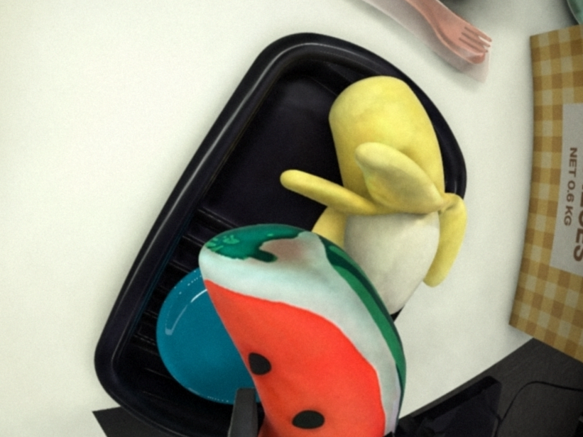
Prompt: I need to line up with the yellow plush banana toy at (407,196). How far sideways? Use mm.
Response: right 44 mm

Prompt: how far forward along the approach axis is the yellow plush banana toy at (407,196) relative to the finger tips
Use mm.
Response: about 47 mm

